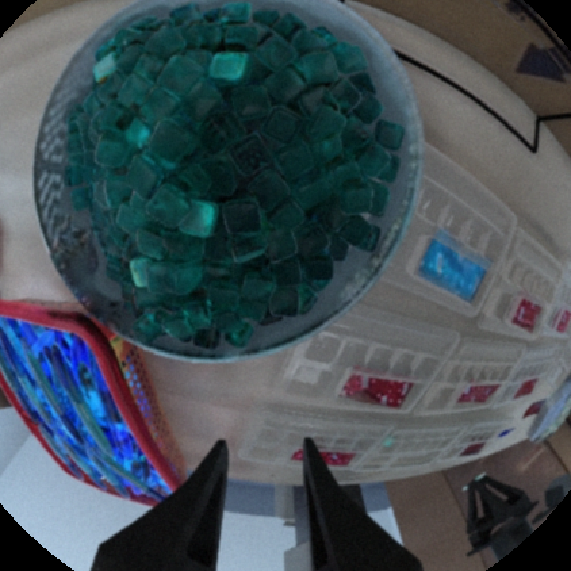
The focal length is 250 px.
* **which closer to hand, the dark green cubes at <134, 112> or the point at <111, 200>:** the point at <111, 200>
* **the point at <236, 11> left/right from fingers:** left by 1.7 cm
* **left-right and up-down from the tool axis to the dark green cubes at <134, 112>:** left by 5.8 cm / up by 14.8 cm
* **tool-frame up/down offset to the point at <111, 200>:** up by 10.8 cm
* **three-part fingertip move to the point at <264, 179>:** right by 0.0 cm / up by 11.3 cm / forward by 4.4 cm
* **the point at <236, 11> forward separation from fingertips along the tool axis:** 5.2 cm
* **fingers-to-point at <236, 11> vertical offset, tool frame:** up by 21.6 cm
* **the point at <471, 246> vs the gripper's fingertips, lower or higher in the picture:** higher
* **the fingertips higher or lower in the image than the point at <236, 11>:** lower
